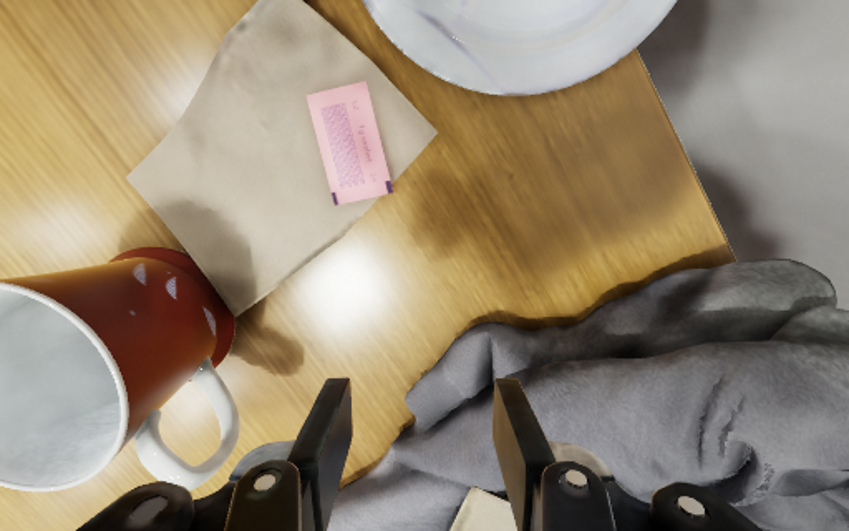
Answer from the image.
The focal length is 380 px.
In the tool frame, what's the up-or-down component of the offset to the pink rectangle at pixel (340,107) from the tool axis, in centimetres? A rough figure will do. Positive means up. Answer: 11
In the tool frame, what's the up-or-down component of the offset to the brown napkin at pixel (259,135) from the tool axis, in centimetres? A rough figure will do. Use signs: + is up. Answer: 9
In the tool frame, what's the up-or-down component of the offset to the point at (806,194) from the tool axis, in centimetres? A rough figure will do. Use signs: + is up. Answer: 5
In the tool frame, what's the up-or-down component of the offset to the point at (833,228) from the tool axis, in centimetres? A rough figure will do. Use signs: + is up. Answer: 3
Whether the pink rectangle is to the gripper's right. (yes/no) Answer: no
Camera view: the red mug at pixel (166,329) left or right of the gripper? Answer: left
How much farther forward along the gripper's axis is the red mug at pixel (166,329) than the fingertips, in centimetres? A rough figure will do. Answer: 6
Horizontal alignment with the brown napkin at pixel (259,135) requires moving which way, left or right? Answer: left
